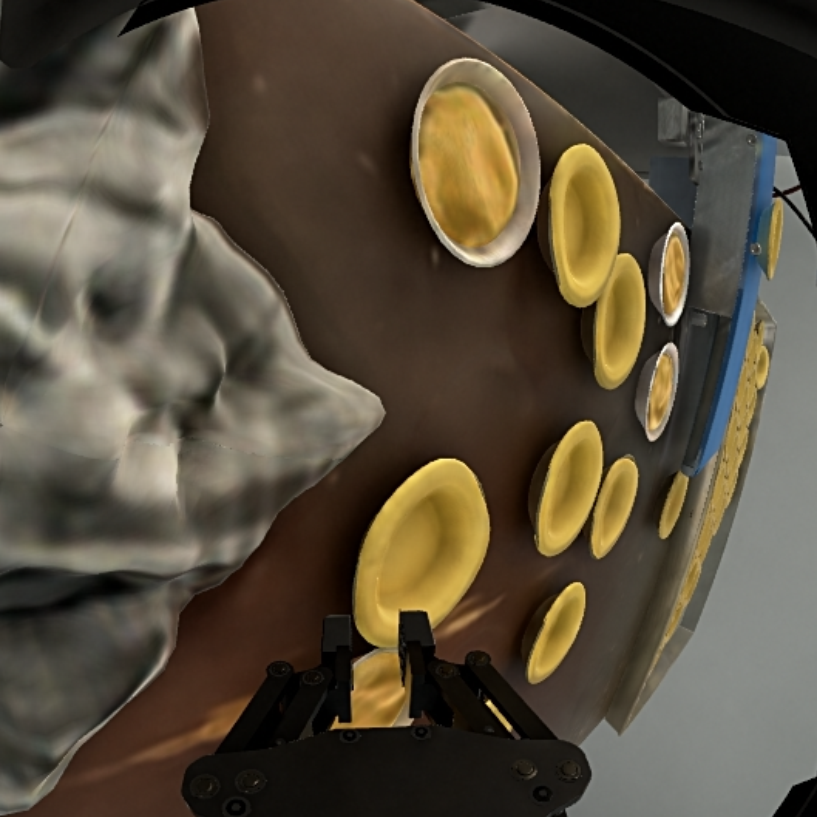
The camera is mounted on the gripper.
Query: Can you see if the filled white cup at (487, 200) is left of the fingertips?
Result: no
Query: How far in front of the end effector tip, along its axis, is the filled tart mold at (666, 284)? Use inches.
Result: 7.9 inches
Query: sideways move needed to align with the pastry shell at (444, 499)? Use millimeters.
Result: right: 29 millimeters
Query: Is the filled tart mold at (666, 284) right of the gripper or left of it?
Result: right
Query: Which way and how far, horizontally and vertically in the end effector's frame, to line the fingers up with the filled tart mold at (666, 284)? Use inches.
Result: right: 8.2 inches / up: 3.9 inches
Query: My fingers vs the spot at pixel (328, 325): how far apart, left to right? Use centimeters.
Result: left: 1.4 centimeters
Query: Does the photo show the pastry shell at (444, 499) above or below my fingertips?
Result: above
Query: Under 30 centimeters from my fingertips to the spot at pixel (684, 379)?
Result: no
